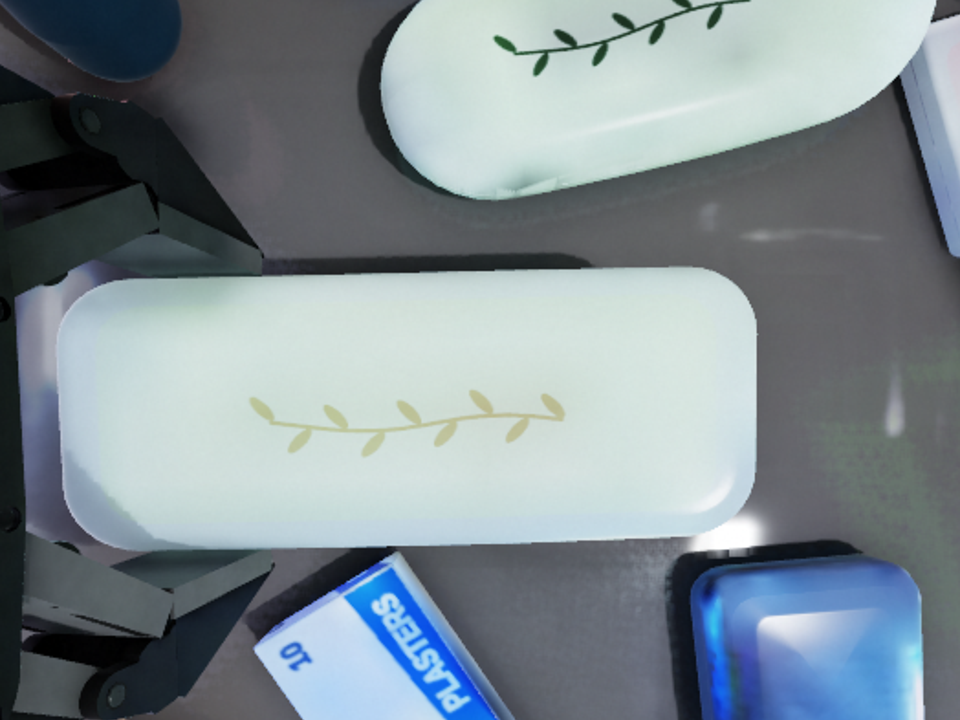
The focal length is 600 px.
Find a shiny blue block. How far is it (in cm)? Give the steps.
Position in the image: (788, 686)
Edge pixels: (698, 682), (923, 668)
Size in pixels = sqrt((923 - 698)^2 + (682 - 668)^2) = 225 px
True size: about 6.5 cm
Distance = focal length * true size / size in pixels = 600 * 6.5 / 225 = 17.3 cm
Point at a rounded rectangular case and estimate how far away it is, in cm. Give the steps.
Position in the image: (314, 361)
Edge pixels: (59, 417), (756, 401)
Size in pixels = sqrt((756 - 59)^2 + (417 - 401)^2) = 697 px
True size: about 15.8 cm
Distance = focal length * true size / size in pixels = 600 * 15.8 / 697 = 13.6 cm
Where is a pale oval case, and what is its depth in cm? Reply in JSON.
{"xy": [819, 6], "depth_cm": 16.2}
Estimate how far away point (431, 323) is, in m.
0.135
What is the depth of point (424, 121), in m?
0.164
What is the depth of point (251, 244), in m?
0.145
